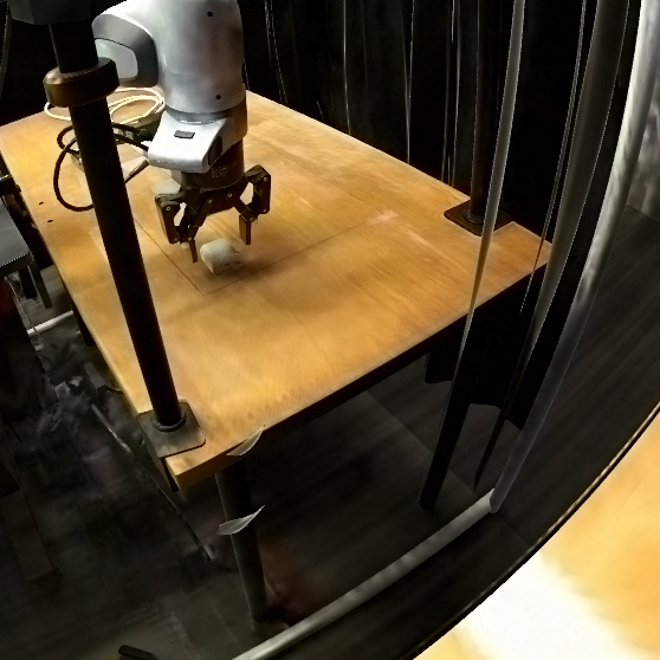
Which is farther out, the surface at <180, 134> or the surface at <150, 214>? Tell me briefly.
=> The farther one is the surface at <150, 214>.
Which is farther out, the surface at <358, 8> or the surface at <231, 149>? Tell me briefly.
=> The farther one is the surface at <358, 8>.
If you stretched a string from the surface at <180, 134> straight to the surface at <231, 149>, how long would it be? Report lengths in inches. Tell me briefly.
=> That's roughly 2.7 inches.
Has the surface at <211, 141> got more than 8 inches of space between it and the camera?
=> Yes
